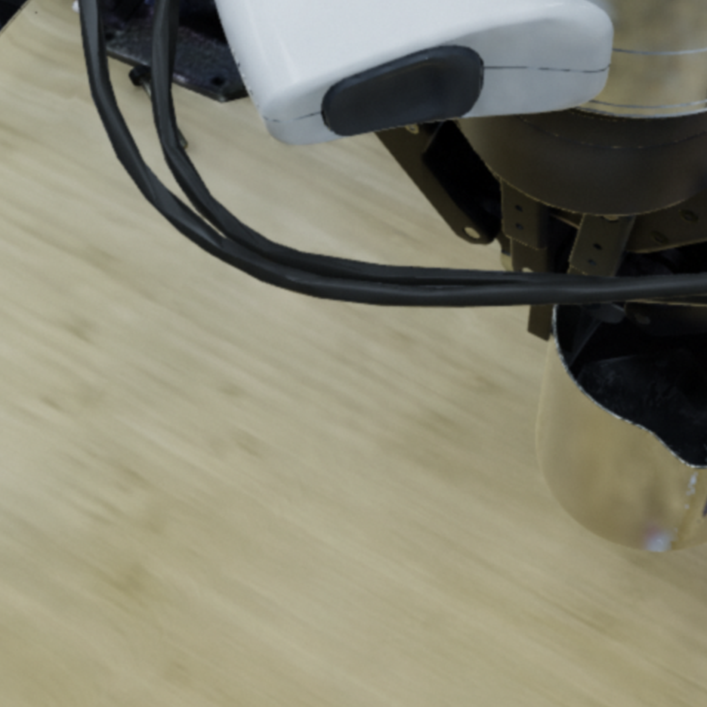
[request] How far is point column 519, row 253 from point column 559, row 477? (in mm)
[reply] roughly 93 millimetres
[request] How do point column 187, row 645 and point column 519, row 253 compare, which is closer to the camera?
[reply] point column 519, row 253
[request] What's the camera's distance to point column 675, row 595? (in mm)
[reply] roughly 700 millimetres
[request] How far is point column 675, row 595 to point column 37, row 417? (in mm)
[reply] roughly 269 millimetres
[request] please estimate depth for point column 559, row 477
(in mm)
[reply] roughly 553 millimetres
[request] Let me check the distance from point column 592, row 176 to point column 83, row 170. (in mm)
[reply] roughly 453 millimetres
